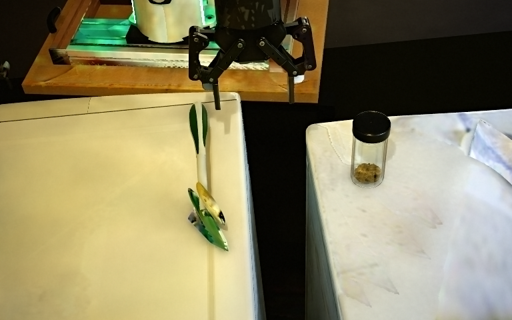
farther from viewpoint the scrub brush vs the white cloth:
the white cloth
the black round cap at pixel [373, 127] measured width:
1.9 inches
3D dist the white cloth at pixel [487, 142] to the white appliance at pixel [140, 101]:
20.2 inches
